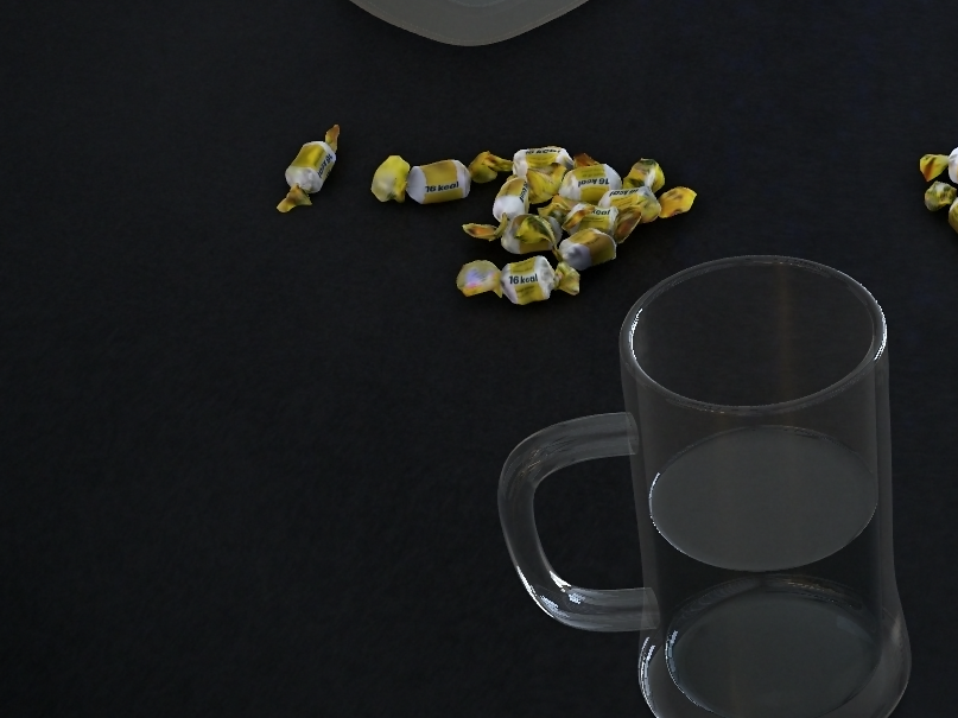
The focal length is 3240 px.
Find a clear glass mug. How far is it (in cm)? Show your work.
Pixel: (803, 537)
Opposite edges: (498, 510), (891, 480)
Size in pixels = √((891 - 498)² + (510 - 480)²) = 394 px
Physical size ≈ 12.9 cm
Distance = focal length · physical size / size in pixels = 3240 · 12.9 / 394 = 106.1 cm
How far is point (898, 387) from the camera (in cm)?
127.0
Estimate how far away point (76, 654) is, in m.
1.181
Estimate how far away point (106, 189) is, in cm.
143.1
